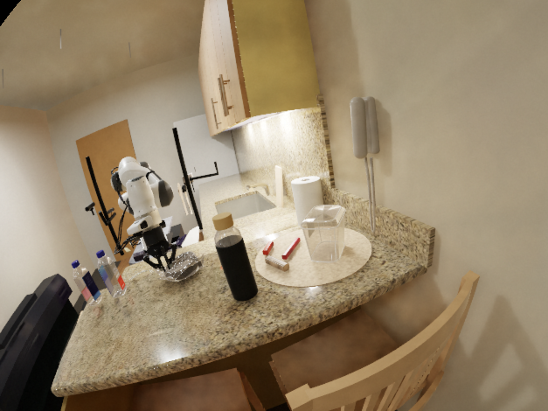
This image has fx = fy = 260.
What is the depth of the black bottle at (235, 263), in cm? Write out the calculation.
Physical size ≈ 7.0 cm
Opposite edges: (222, 268), (249, 260)
Size in the image = √((249 - 222)² + (268 - 260)²) = 28 px
Distance = focal length × physical size / size in the image = 260 × 7.0 / 28 = 65.0 cm
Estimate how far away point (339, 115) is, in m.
0.847
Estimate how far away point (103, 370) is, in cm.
45.0
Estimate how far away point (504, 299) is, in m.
0.451
